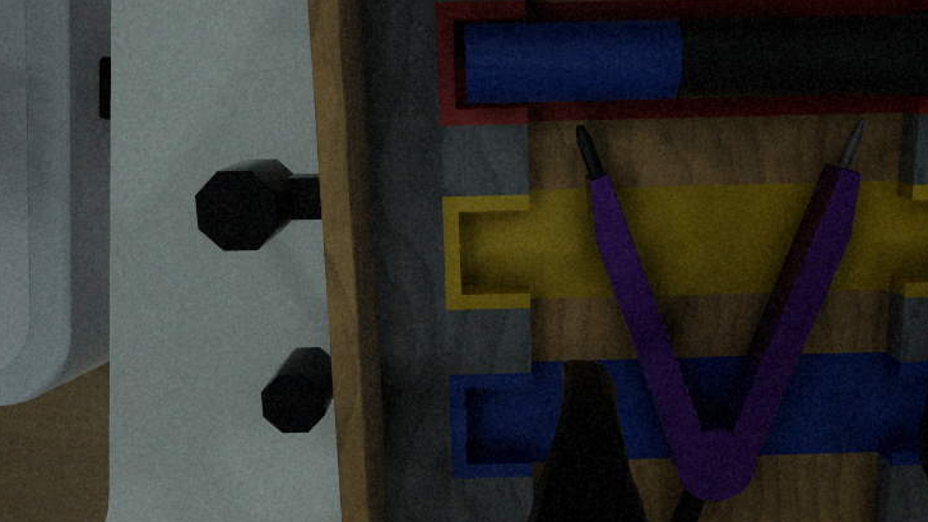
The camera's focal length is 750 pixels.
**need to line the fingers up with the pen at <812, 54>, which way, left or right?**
right

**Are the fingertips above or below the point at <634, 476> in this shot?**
above

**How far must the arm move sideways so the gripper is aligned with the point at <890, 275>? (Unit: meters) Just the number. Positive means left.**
-0.039

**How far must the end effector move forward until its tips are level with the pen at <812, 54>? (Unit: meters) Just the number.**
0.026

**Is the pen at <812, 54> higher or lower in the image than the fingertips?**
higher

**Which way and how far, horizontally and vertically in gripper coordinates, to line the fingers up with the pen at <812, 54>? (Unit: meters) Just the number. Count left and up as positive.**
-0.013, 0.053

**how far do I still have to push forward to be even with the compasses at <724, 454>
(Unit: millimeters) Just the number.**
20

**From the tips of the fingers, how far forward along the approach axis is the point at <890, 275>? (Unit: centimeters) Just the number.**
3.3

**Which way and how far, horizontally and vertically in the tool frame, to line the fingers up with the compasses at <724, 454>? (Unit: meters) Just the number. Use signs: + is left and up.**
-0.004, -0.026

